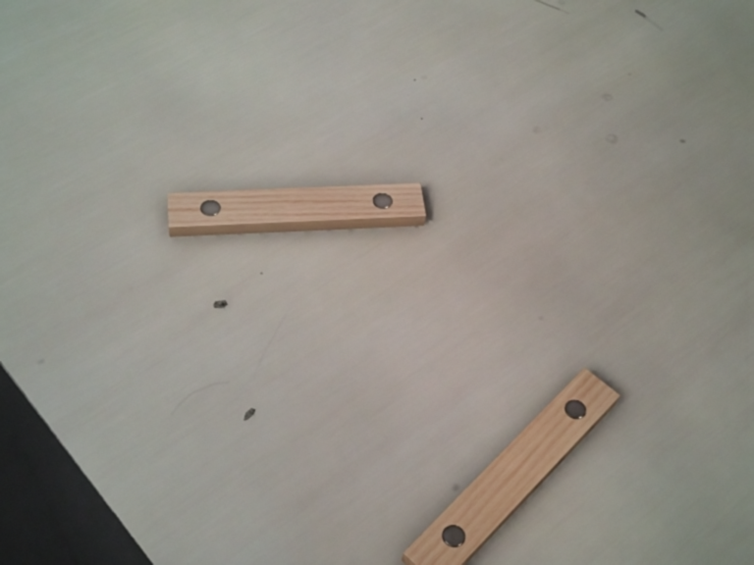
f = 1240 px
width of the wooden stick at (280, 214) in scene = 1.9 cm
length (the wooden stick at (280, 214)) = 10.6 cm
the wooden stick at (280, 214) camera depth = 50.9 cm
